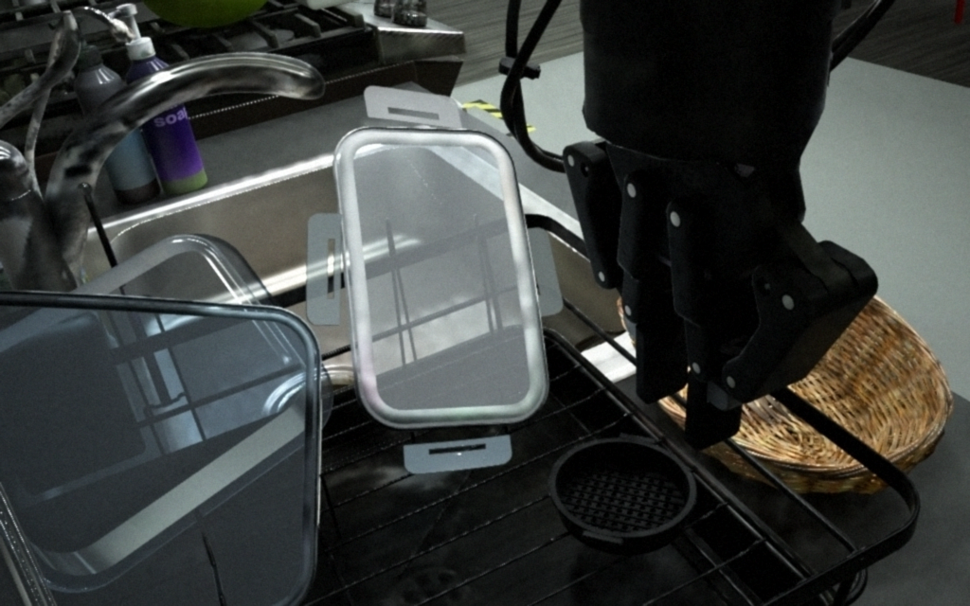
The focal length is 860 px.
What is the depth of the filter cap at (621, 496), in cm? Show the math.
Real span ≈ 6.9 cm
Endpoints: (558, 513), (694, 477)
Span in the image = √((694 - 558)² + (513 - 477)²) = 141 px
Depth = focal length × real span / span in the image = 860 × 6.9 / 141 = 42.1 cm
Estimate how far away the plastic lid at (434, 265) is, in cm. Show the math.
Real span ≈ 20.5 cm
Endpoints: (434, 93), (434, 429)
Span in the image = 429 - 93 = 336 px
Depth = focal length × real span / span in the image = 860 × 20.5 / 336 = 52.5 cm
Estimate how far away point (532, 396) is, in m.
0.49
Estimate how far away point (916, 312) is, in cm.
205.8
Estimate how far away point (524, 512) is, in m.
0.48
